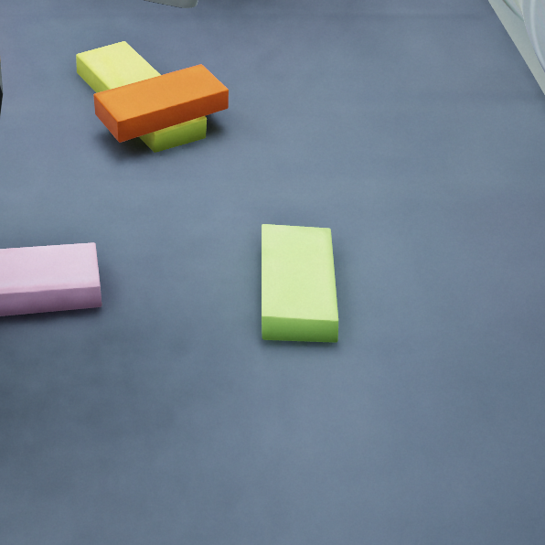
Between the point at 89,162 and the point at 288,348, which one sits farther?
the point at 89,162

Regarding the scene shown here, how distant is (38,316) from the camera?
0.433 metres

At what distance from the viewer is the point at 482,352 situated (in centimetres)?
42.9

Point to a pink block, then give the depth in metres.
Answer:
[74, 277], 0.433 metres

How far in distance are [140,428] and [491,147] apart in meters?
0.259

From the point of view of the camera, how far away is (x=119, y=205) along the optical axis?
0.495 m

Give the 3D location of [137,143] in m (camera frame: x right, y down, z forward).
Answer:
(-0.068, -0.065, 0.537)

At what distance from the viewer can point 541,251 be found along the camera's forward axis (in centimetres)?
48.4

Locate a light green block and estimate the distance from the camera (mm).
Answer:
(287, 249), 455 mm

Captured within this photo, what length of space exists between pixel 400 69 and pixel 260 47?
0.275ft

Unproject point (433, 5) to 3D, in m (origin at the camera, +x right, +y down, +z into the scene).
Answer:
(0.103, -0.171, 0.679)

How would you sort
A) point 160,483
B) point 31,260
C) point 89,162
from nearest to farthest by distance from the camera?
point 160,483, point 31,260, point 89,162

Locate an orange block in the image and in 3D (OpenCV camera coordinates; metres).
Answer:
[165, 111], at (-0.053, -0.079, 0.520)

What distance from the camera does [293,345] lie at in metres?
0.427

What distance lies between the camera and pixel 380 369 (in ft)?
1.373

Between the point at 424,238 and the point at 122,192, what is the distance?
14.3 centimetres

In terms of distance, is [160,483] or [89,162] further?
[89,162]

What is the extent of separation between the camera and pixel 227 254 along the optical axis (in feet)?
1.543

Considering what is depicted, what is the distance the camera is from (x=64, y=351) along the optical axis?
41.8cm

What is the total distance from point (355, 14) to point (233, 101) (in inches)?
5.34
